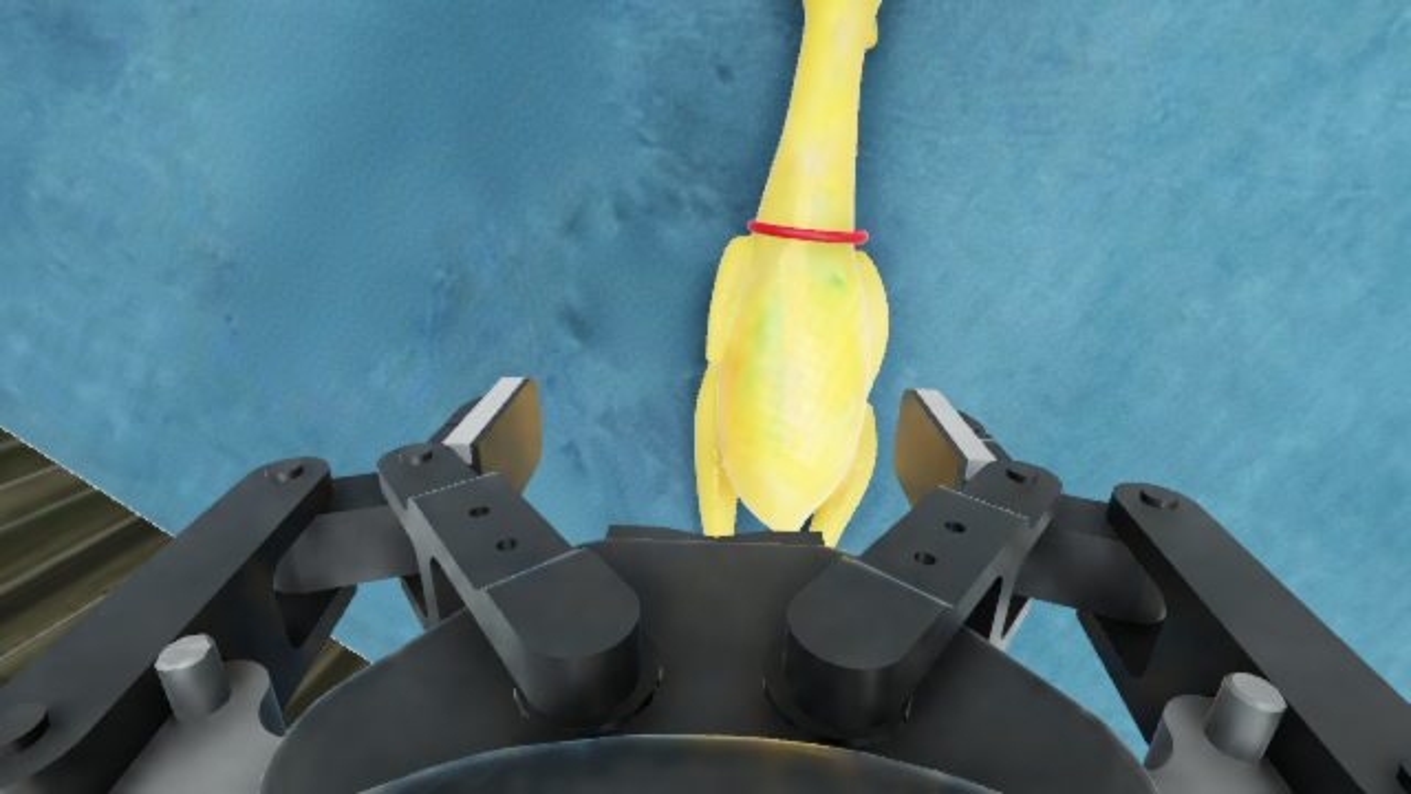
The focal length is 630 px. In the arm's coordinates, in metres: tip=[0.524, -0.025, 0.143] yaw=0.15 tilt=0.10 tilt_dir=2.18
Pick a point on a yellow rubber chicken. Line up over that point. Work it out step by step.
Yellow rubber chicken: pixel (812, 448)
Spot straight below the gripper: (730, 335)
Offset right in the image ≈ 0.033 m
Offset up in the image ≈ -0.039 m
Image right, in the arm's axes = (cos(yaw), sin(yaw)) = (cos(0.15), sin(0.15)) = (0.989, 0.149)
Image up, in the arm's axes = (-sin(yaw), cos(yaw)) = (-0.149, 0.989)
Move = offset right · image right + offset up · image up = 0.033 · (0.989, 0.149) + (-0.039) · (-0.149, 0.989) = (0.038, -0.034) m
Target = tip + move = (0.524, -0.025) + (0.038, -0.034) = (0.562, -0.059) m
Distance to move = √(0.038² + (-0.034)²) = 0.051 m
Lined up to begin with (within 0.02 m)? 0.051 ≥ 0.02, so no
